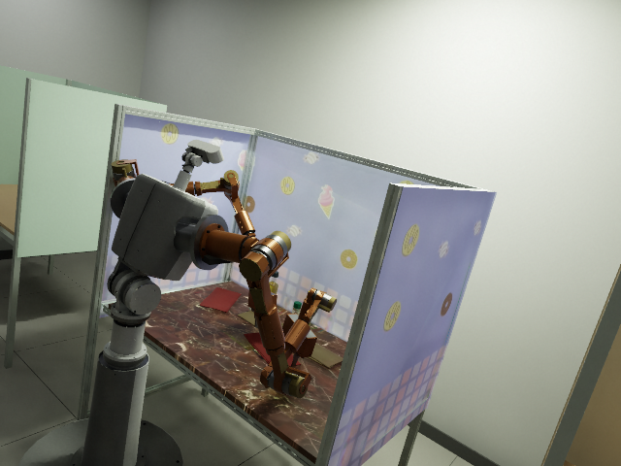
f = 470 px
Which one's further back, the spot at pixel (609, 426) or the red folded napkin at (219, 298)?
The red folded napkin at (219, 298)

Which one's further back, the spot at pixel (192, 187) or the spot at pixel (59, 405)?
The spot at pixel (59, 405)

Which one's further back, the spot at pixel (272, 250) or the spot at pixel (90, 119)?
The spot at pixel (90, 119)

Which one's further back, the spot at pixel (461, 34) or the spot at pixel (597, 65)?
The spot at pixel (461, 34)

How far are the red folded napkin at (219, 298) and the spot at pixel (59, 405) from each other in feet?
Around 3.4 feet

